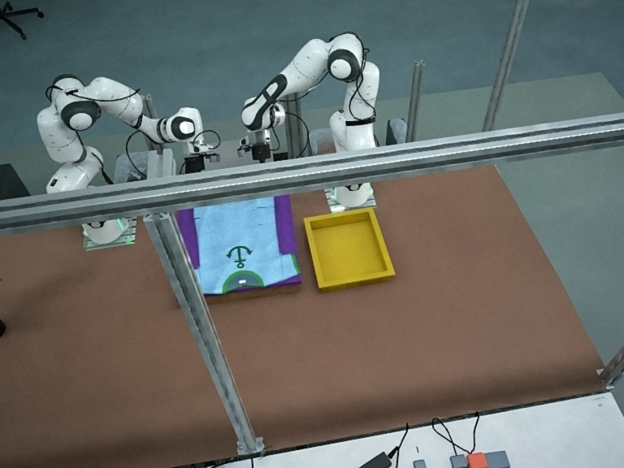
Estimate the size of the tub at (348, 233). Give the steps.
Actual span: about 28.8 cm
Edge pixels: (312, 256), (384, 242)
Span in the image = sqrt((384 - 312)^2 + (256 - 242)^2) = 73 px
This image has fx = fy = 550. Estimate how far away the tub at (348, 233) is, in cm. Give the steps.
Distance = focal length * actual span / span in the image = 550 * 28.8 / 73 = 217.0 cm
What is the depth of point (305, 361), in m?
1.906
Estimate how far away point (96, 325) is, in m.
2.039
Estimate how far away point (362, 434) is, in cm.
173.8
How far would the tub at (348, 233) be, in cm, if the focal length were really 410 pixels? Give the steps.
Distance = focal length * actual span / span in the image = 410 * 28.8 / 73 = 161.8 cm
